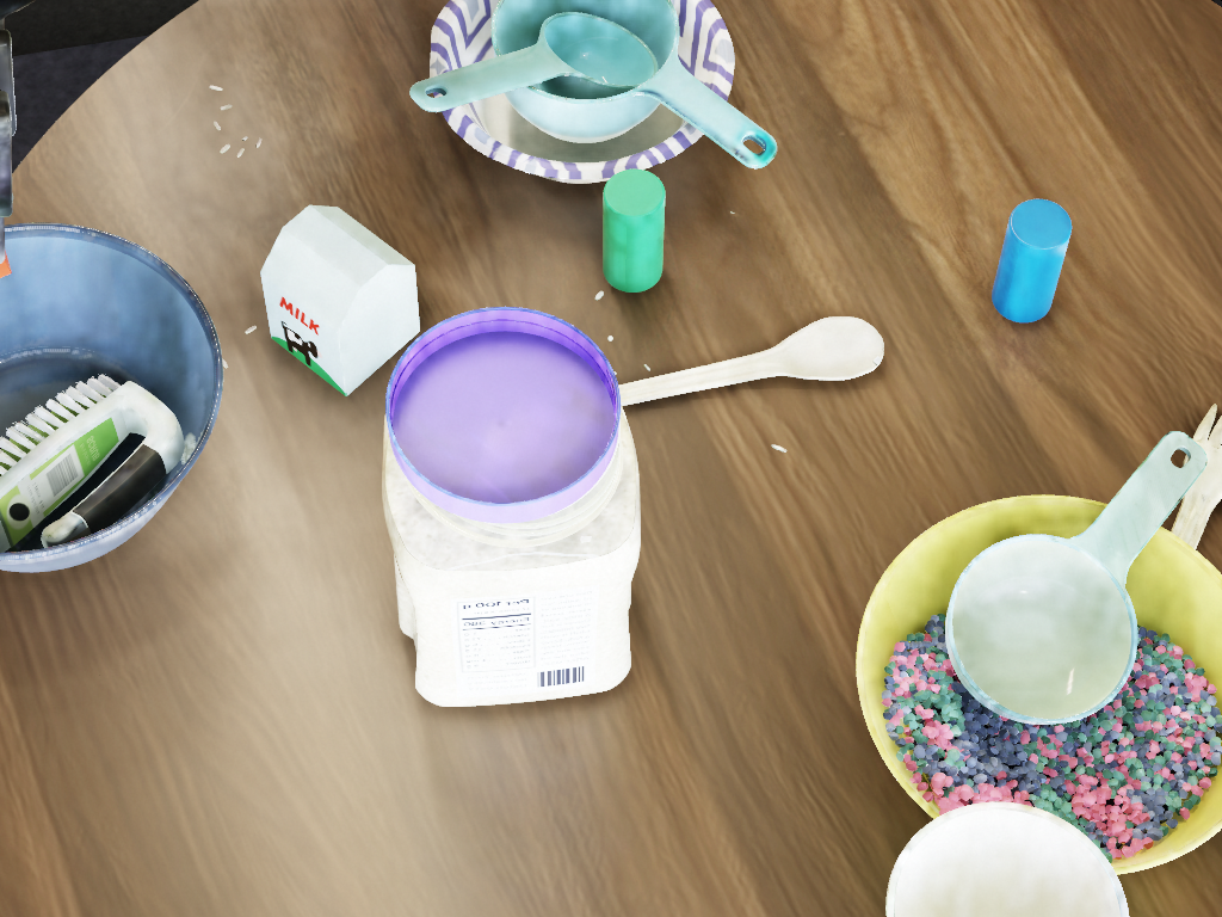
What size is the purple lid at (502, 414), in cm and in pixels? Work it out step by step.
Physical span ~ 9.3 cm
Endpoints: (385, 414), (620, 414)
Apparent span = 620 - 385 = 235 px
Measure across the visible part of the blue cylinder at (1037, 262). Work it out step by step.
Physical span ~ 2.8 cm
Endpoints: (1001, 253), (1060, 268)
Apparent span = sqrt((1060 - 1001)**2 + (268 - 253)**2) = 61 px
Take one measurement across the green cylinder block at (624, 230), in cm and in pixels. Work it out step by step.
Physical span ~ 2.8 cm
Endpoints: (602, 230), (663, 230)
Apparent span = 663 - 602 = 61 px
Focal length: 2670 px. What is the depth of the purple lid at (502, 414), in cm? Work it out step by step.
Depth = focal length * physical span / apparent span = 2670 * 9.3 / 235 = 105.7 cm
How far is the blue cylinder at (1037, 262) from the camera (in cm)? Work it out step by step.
Depth = focal length * physical span / apparent span = 2670 * 2.8 / 61 = 122.6 cm
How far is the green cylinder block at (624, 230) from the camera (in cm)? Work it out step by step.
Depth = focal length * physical span / apparent span = 2670 * 2.8 / 61 = 122.6 cm
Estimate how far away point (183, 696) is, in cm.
116.6
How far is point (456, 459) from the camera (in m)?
1.052
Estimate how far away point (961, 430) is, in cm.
124.6
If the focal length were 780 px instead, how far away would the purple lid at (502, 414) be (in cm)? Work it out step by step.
Depth = focal length * physical span / apparent span = 780 * 9.3 / 235 = 30.9 cm
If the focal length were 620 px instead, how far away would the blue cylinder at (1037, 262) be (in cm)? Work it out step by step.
Depth = focal length * physical span / apparent span = 620 * 2.8 / 61 = 28.5 cm
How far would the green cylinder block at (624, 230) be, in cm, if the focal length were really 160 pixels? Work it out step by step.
Depth = focal length * physical span / apparent span = 160 * 2.8 / 61 = 7.3 cm
